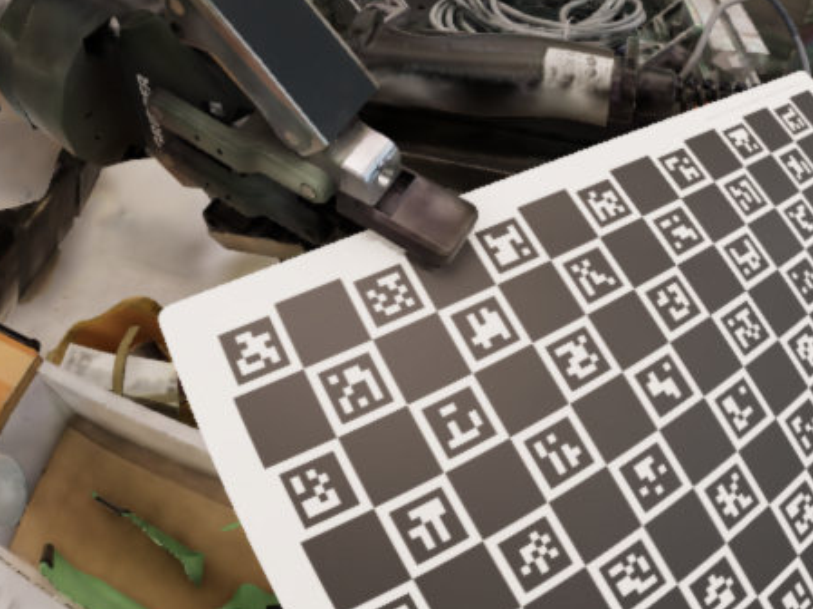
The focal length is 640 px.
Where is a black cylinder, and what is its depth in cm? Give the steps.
Location: (493, 89)
Edge pixels: (540, 115), (548, 37)
Span in the image = sqrt((548 - 540)^2 + (115 - 37)^2) = 78 px
Real span: about 4.6 cm
Distance = focal length * real span / span in the image = 640 * 4.6 / 78 = 37.7 cm
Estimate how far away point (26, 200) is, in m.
0.256
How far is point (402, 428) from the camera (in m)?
0.158
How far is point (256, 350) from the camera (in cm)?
16.1
